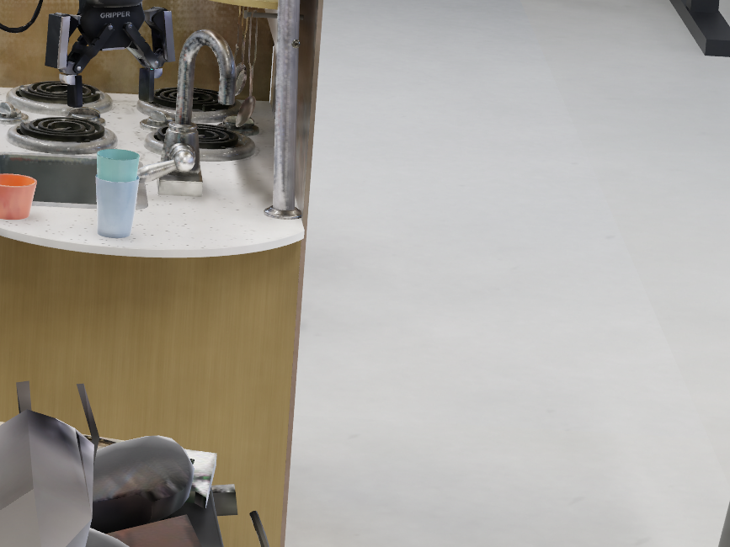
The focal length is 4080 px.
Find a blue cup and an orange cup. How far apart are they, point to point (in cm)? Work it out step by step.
Blue cup: pixel (114, 207), depth: about 450.9 cm
Orange cup: pixel (3, 201), depth: about 456.3 cm
Offset across the image: about 12.5 cm
Depth offset = 456.3 - 450.9 = 5.4 cm
Total distance = sqrt(offset across the image^2 + depth offset^2) = sqrt(12.5^2 + 5.4^2) = 13.6 cm
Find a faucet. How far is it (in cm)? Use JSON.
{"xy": [189, 73], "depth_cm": 473.3}
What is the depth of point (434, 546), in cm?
529.2
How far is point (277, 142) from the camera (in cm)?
464.4
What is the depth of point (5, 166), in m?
4.871
